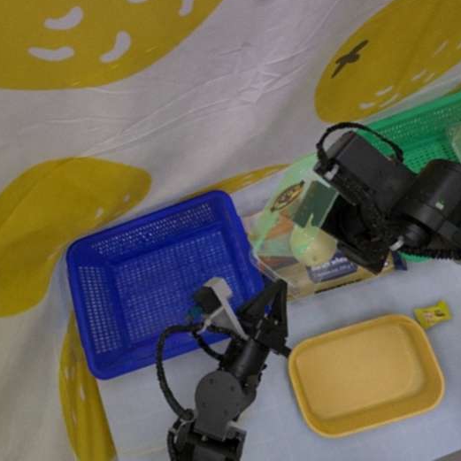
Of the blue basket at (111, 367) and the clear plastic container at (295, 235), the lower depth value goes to the clear plastic container.
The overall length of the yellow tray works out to 25cm.
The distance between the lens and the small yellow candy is 74cm.
